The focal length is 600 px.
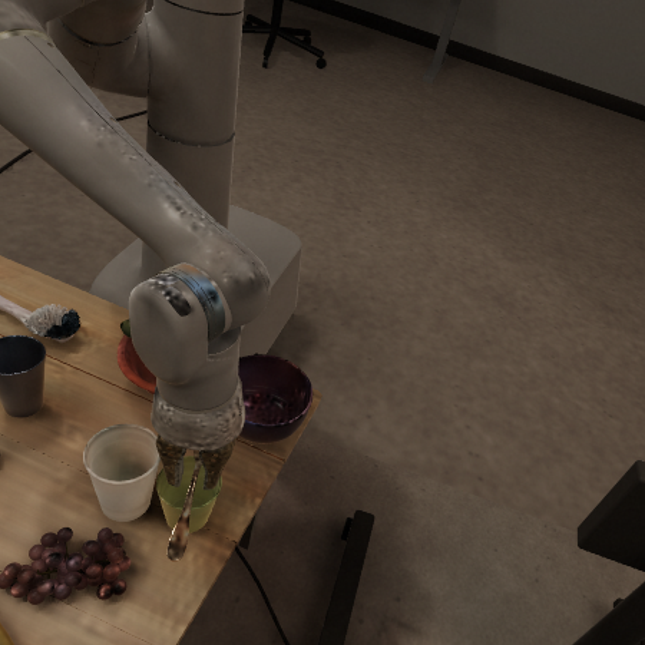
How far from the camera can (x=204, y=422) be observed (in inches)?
23.93

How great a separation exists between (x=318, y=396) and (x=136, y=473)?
0.317 meters

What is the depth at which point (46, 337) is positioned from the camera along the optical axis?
0.991 metres

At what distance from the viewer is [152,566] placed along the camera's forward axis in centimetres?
74.5

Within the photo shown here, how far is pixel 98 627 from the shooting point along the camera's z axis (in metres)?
0.685

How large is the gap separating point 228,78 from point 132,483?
0.688 meters

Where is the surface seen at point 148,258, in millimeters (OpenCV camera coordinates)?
(-355, -130, 1267)

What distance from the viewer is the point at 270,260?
4.991 ft

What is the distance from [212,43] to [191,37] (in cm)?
3.3

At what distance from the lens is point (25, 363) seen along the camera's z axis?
87.6 centimetres

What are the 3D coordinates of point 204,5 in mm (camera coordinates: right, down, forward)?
(-178, -484, 943)

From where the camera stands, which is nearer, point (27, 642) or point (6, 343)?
point (27, 642)

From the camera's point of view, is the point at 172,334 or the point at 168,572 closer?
the point at 172,334

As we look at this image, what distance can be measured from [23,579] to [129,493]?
0.447 feet

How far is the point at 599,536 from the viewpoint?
2.077ft

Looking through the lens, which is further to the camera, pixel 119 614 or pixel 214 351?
pixel 119 614

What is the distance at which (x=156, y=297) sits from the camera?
503mm

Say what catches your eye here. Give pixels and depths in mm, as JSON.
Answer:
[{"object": "white cup", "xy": [121, 485], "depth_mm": 707}, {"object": "metal fork", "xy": [179, 535], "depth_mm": 700}, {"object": "dark red grapes", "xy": [109, 542], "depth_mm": 729}]
